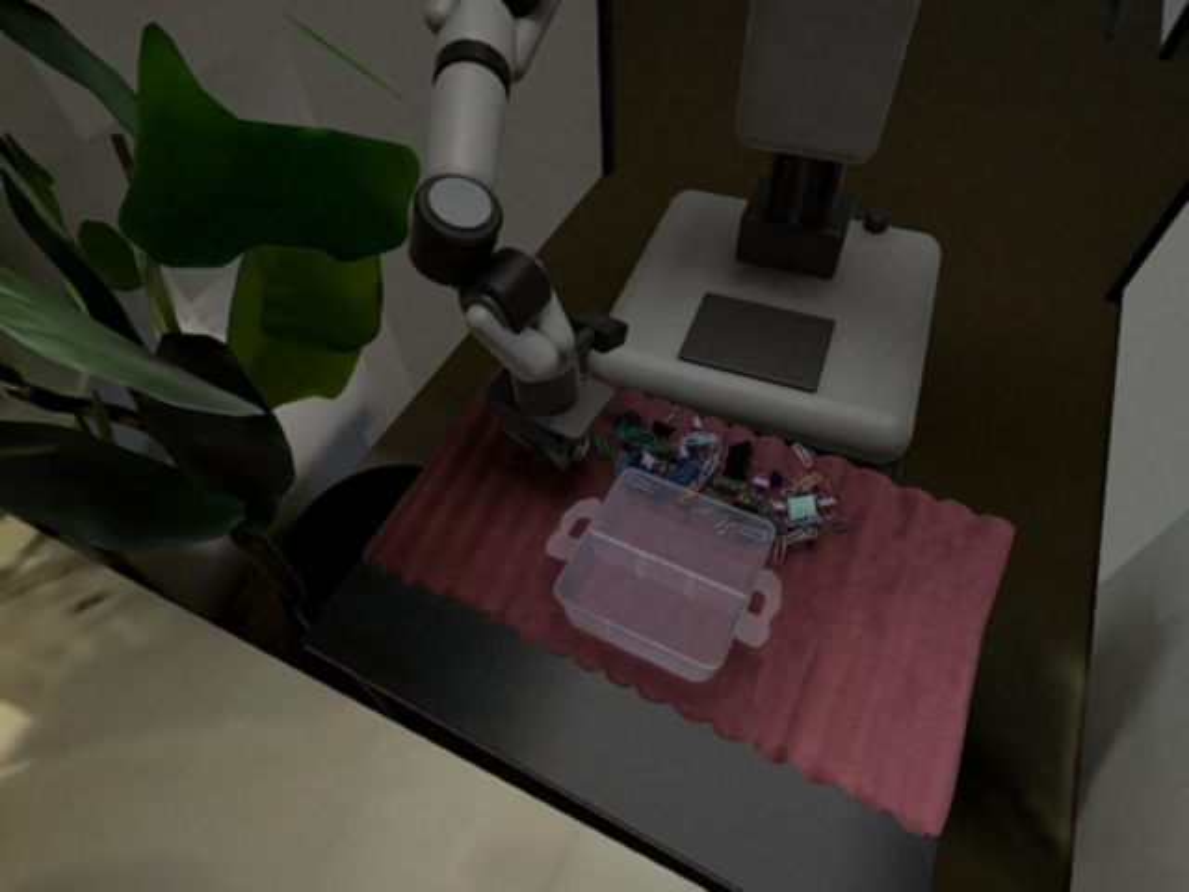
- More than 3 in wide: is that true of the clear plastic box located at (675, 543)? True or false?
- true
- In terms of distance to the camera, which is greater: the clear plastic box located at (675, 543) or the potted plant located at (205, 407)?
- the clear plastic box
